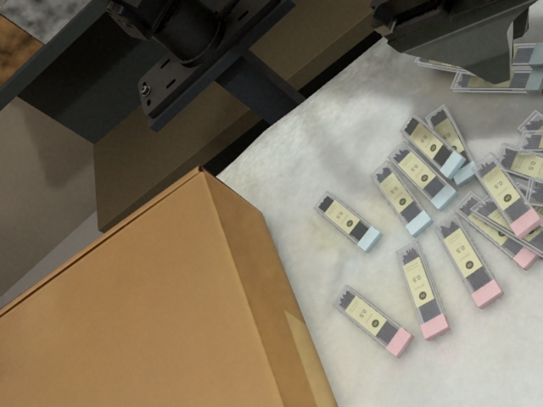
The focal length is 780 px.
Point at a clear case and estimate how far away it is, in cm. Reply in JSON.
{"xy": [416, 213], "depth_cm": 56.2}
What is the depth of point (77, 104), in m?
1.869
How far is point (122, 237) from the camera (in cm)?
61.3
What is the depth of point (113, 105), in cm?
189.1
